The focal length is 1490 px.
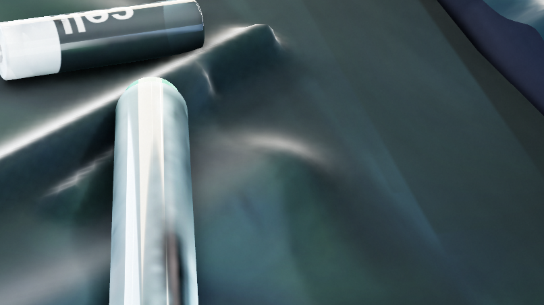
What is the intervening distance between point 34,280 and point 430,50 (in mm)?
140

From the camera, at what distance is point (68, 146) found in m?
0.328

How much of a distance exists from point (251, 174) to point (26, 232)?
0.165 ft

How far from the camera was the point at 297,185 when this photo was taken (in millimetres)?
325

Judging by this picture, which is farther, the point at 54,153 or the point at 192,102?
the point at 192,102

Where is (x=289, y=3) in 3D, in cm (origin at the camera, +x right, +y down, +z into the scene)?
(0.5, -4.0, 40.5)

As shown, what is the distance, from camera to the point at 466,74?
379 millimetres

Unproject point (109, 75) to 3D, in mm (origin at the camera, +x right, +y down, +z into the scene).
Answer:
(-40, -19, 365)

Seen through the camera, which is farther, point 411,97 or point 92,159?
point 411,97

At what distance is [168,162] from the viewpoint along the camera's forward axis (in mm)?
307

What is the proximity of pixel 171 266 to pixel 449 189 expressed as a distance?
3.27 inches

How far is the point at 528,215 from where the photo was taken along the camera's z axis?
0.329 m

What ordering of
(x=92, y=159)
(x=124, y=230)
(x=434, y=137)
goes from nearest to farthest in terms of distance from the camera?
(x=124, y=230), (x=92, y=159), (x=434, y=137)

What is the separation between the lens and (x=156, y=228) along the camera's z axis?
28.6 centimetres

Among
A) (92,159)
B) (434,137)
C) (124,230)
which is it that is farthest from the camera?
(434,137)

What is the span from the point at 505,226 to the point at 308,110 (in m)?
0.060

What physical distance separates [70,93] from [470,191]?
0.098 metres

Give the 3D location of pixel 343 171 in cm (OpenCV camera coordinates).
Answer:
(1.6, 0.4, 33.7)

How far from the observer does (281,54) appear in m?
0.379

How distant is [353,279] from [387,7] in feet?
0.400

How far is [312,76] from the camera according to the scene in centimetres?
37.3

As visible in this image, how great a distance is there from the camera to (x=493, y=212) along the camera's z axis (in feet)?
1.080

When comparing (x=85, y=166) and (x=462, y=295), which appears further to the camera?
(x=85, y=166)
